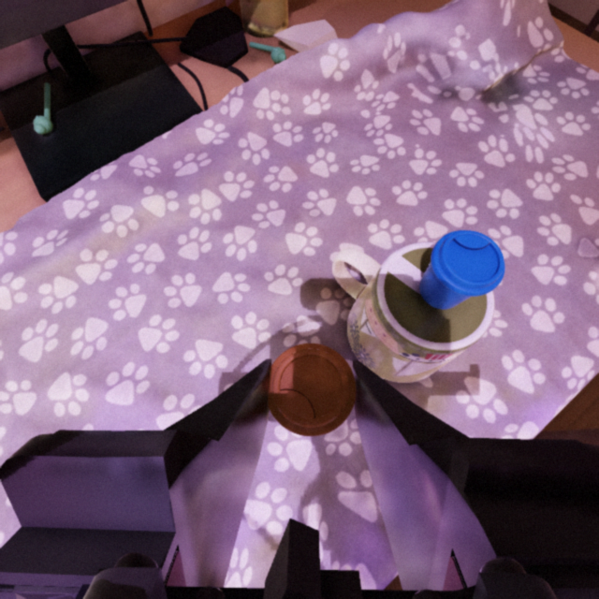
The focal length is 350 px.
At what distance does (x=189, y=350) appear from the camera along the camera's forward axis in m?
0.305

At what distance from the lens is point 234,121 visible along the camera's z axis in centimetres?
38.8

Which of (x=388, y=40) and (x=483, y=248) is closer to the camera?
(x=483, y=248)

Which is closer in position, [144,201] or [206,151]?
[144,201]

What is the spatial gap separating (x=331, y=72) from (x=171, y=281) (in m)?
0.288

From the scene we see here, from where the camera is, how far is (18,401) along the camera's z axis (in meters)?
0.291

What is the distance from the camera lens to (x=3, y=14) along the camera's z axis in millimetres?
284

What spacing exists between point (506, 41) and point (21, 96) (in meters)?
0.575

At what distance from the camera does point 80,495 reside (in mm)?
60

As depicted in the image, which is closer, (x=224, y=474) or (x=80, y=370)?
(x=224, y=474)

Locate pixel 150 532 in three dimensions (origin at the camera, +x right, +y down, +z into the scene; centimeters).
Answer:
(-2.7, 4.1, 6.3)

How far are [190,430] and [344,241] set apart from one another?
28.0 centimetres

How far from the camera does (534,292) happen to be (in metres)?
0.318

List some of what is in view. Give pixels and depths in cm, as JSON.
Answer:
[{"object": "small brown toy cup", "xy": [320, 390], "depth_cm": 12.7}, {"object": "small blue container", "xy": [470, 255], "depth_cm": 18.6}, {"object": "teal stick", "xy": [41, 124], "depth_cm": 38.4}]

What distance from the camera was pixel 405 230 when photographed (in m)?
0.347

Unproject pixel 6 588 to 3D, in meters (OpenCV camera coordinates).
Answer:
(-0.048, 0.047, 0.057)

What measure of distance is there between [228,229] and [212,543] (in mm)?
298

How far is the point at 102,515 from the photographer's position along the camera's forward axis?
62 millimetres
